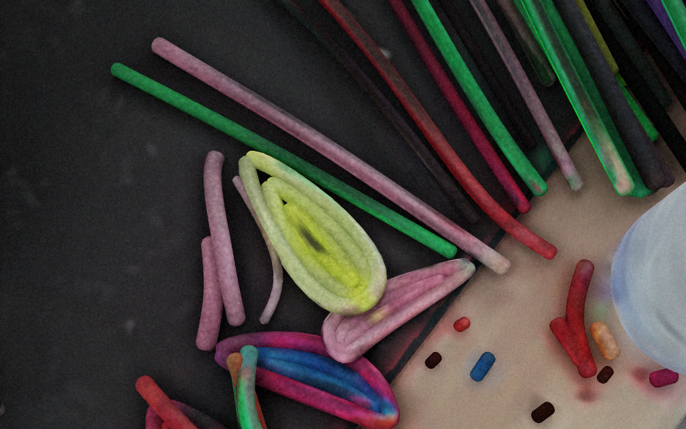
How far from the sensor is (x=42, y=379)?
32.5 centimetres

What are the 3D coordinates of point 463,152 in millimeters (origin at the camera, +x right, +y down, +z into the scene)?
(43, -22, 358)

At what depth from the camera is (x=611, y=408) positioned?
13.38 inches

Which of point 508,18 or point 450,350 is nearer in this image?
point 450,350

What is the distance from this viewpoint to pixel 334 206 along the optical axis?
34.3 centimetres

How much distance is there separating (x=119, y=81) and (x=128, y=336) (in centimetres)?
9.2

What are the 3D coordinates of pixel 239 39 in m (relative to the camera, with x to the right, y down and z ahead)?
(-0.038, -0.064, 0.364)

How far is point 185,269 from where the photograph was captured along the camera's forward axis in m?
0.338

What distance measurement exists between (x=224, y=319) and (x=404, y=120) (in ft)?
0.316

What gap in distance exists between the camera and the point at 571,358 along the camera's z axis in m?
0.340

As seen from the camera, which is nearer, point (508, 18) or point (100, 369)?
point (100, 369)

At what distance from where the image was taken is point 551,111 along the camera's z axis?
0.365 m

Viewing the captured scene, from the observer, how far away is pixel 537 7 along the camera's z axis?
0.345 meters

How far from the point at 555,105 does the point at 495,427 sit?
11.9cm

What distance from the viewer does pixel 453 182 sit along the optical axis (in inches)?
13.74

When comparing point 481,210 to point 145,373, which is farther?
point 481,210

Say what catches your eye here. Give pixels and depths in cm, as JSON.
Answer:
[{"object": "pink pipe cleaner stem", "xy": [218, 215], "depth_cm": 33.4}, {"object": "green pipe cleaner", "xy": [465, 76], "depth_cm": 36.0}, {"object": "maroon pipe cleaner", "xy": [492, 162], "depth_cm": 35.3}, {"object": "thin pink stick", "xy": [497, 261], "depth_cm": 34.1}]

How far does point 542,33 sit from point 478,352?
112mm
